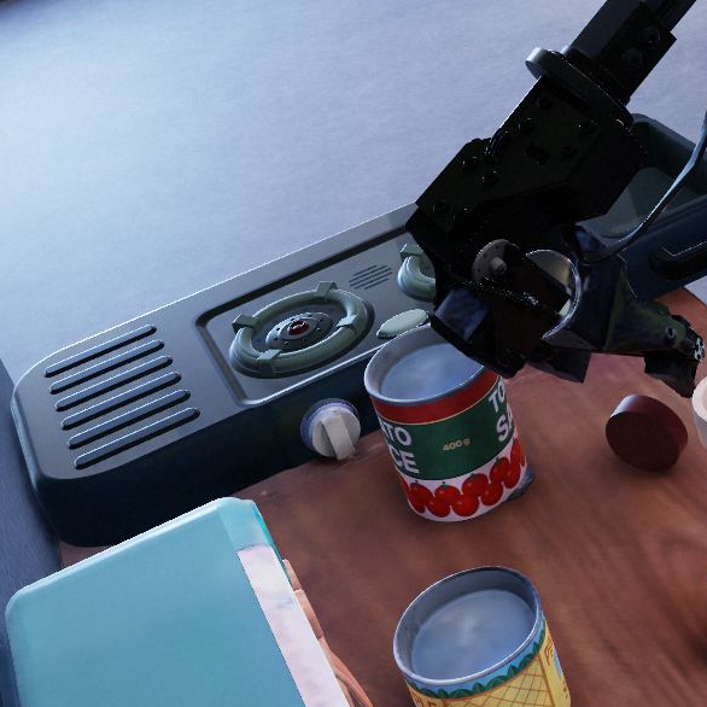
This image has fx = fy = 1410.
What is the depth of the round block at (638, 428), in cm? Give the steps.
Actual size: about 4.0 cm
Edges: (614, 412), (680, 456)
Size in the image = sqrt((680 - 614)^2 + (456 - 412)^2) = 79 px
Depth = focal length * actual size / size in the image = 1410 * 4.0 / 79 = 71.4 cm
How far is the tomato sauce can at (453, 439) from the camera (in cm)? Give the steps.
Actual size: about 10.4 cm
Edges: (413, 328), (482, 515)
Size in the image = sqrt((482 - 413)^2 + (515 - 328)^2) = 199 px
Depth = focal length * actual size / size in the image = 1410 * 10.4 / 199 = 73.7 cm
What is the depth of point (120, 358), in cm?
86.5
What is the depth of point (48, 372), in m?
0.870
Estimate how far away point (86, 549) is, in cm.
78.3
